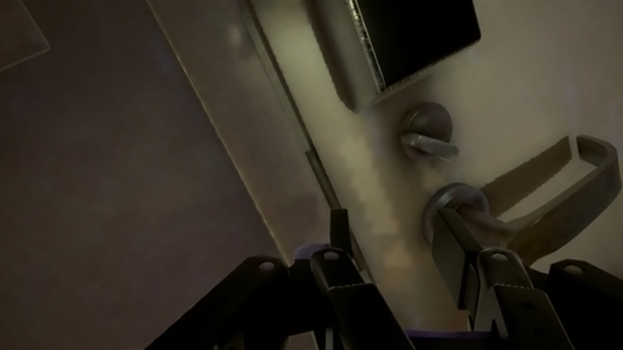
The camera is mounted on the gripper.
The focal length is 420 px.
- Pixel x=348, y=42 is how far from the camera?
a. 153 millimeters
b. 306 millimeters
c. 216 millimeters
d. 108 millimeters
- c.
- Pixel x=422, y=287 vs pixel x=324, y=59: is the first one farther from the camera?
a. Yes
b. No
- a.
- How far apart, point to point, are pixel x=348, y=42 and pixel x=608, y=130?
a. 244 millimeters
b. 550 millimeters
c. 366 millimeters
d. 827 millimeters
- a.
- Pixel x=608, y=130 is less than 700 millimeters from camera, true?
a. No
b. Yes
- b.
- Guess how far pixel x=450, y=152 is from the lens.
a. 391 millimeters
b. 258 millimeters
- b.
- Between pixel x=450, y=152 and pixel x=341, y=135, how far is it?
a. 98 millimeters
b. 49 millimeters
c. 35 millimeters
d. 69 millimeters
- d.
